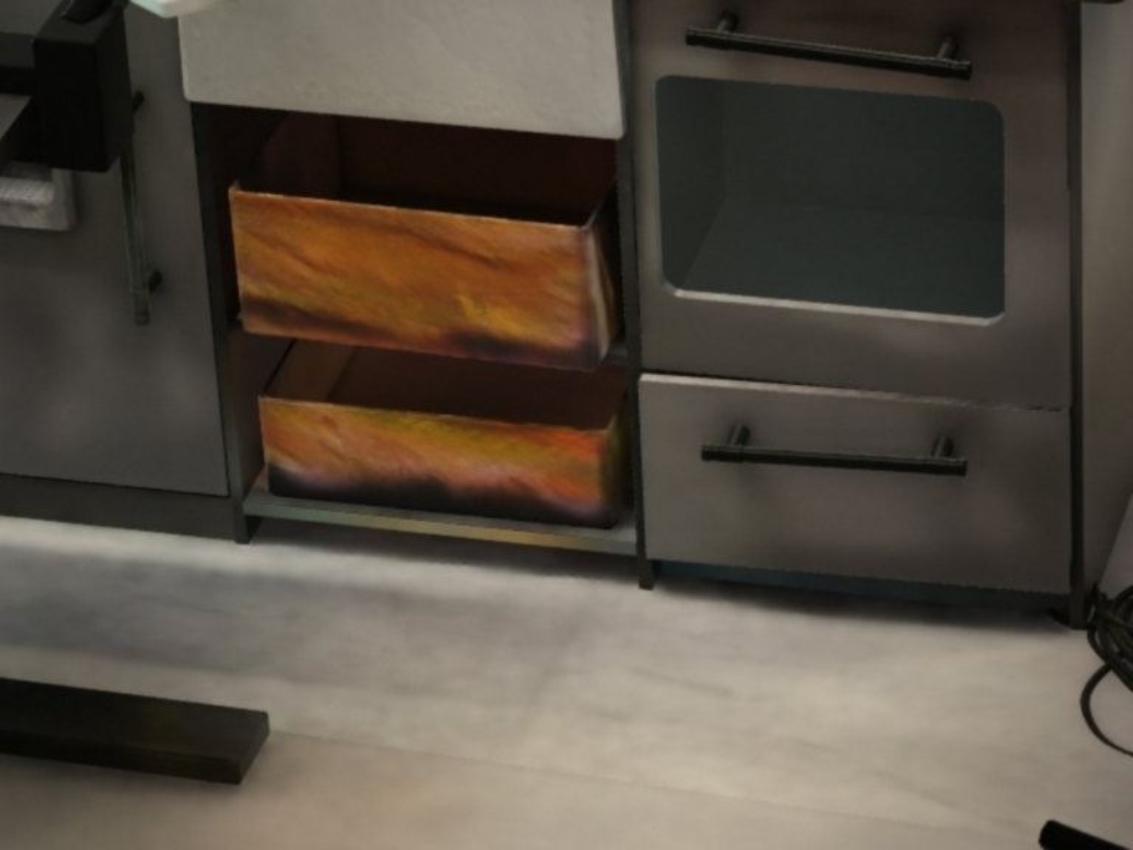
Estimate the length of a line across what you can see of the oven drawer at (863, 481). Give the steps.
Actual size ~ 33.4 cm
Edge pixels: (641, 463), (1071, 499)
Size in the image = sqrt((1071 - 641)**2 + (499 - 463)**2) = 432 px
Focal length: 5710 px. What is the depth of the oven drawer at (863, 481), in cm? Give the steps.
Distance from the camera = focal length * actual size / size in the image = 5710 * 33.4 / 432 = 441.5 cm
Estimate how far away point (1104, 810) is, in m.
4.22
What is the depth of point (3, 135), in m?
3.71
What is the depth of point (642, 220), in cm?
434.2
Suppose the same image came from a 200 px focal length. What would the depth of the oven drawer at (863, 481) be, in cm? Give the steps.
Distance from the camera = focal length * actual size / size in the image = 200 * 33.4 / 432 = 15.5 cm
